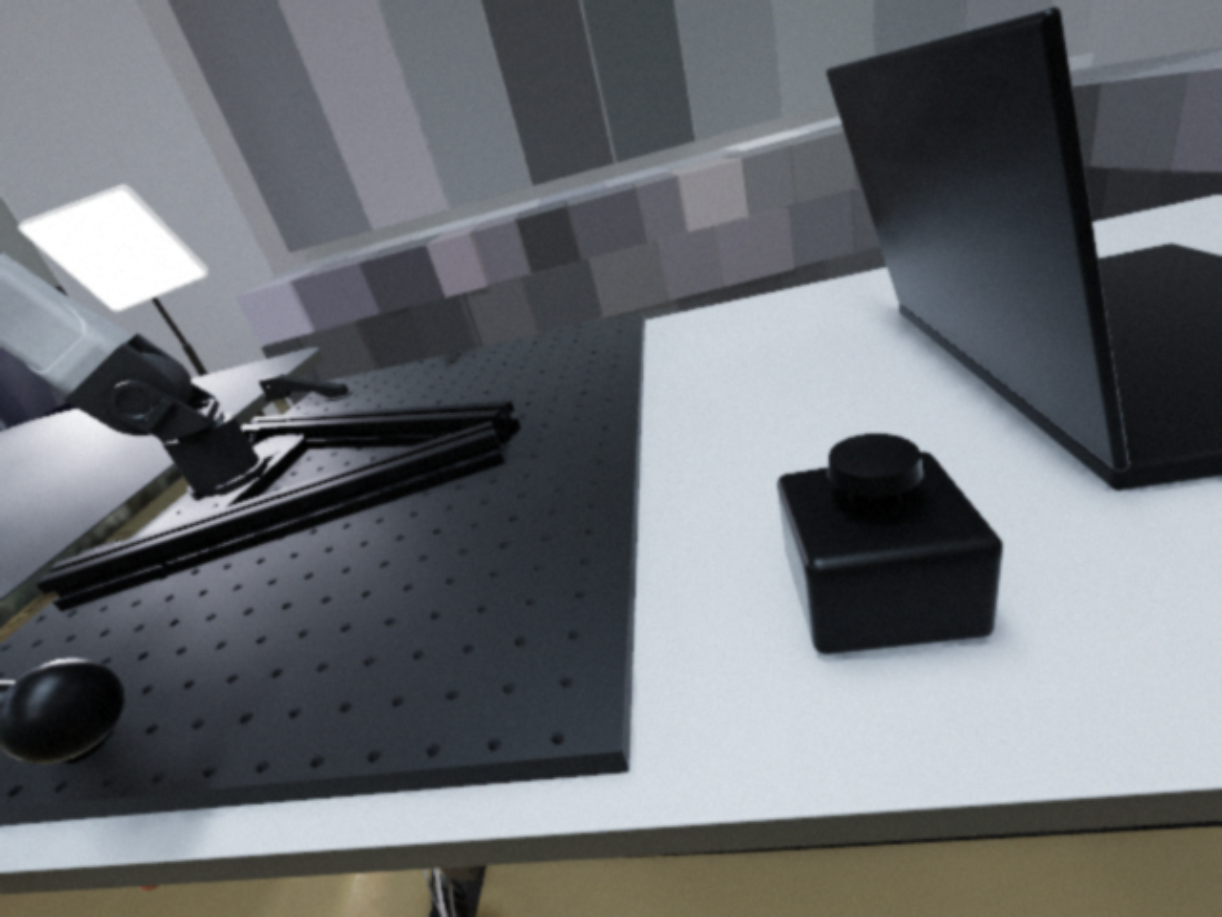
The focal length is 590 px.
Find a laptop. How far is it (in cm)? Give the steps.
Pixel: (1018, 232)
Edge pixels: (981, 27), (1123, 490)
Span in the image = √((1123 - 981)² + (490 - 27)²) = 484 px
Physical span ≈ 24.6 cm
Depth = focal length · physical span / span in the image = 590 · 24.6 / 484 = 30.0 cm
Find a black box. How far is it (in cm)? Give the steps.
Pixel: (877, 495)
Edge pixels: (881, 433), (904, 647)
Span in the image = √((904 - 881)² + (647 - 433)²) = 215 px
Physical span ≈ 9.8 cm
Depth = focal length · physical span / span in the image = 590 · 9.8 / 215 = 26.9 cm
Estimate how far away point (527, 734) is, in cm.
26.6
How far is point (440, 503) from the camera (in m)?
0.473
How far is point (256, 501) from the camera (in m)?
0.487
